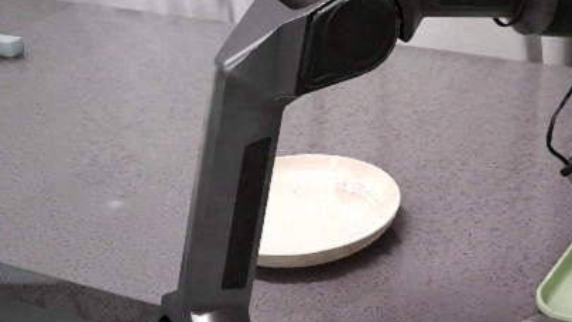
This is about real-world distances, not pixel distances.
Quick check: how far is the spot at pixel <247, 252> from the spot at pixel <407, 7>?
Around 205 mm.
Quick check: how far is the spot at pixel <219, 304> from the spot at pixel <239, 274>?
Around 26 mm.
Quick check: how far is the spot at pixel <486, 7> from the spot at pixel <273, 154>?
Around 186 mm.
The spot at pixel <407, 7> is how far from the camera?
Around 812 mm.
